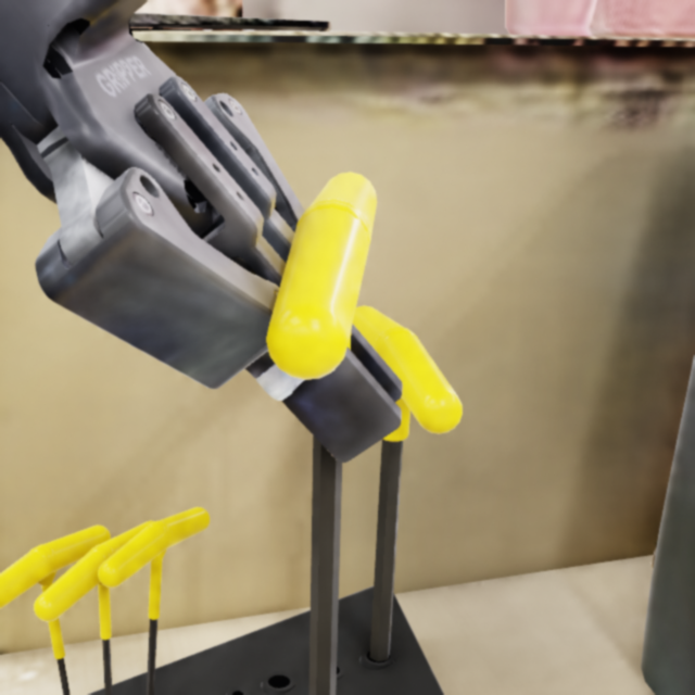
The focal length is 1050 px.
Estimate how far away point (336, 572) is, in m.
0.32
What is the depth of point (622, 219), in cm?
61.1
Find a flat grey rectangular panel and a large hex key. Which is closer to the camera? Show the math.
Flat grey rectangular panel: pixel (191, 23), depth: about 54.3 cm
Large hex key: pixel (337, 274), depth: about 23.8 cm
Compare the depths: 23.8 < 54.3
Closer: large hex key
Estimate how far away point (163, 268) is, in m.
0.22
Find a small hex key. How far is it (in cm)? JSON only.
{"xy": [118, 568], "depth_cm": 43.2}
